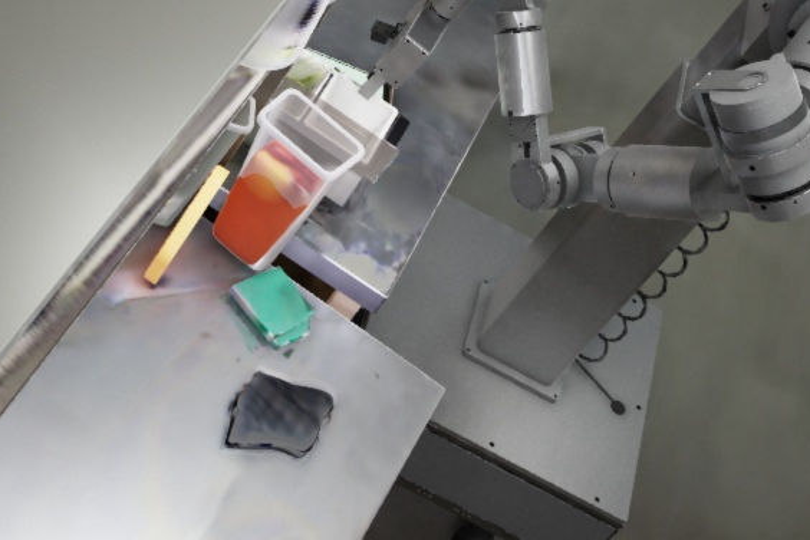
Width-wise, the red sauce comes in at 0.09 m.
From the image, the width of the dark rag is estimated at 0.12 m.
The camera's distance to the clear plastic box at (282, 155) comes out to 2.92 m.
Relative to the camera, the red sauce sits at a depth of 3.00 m.
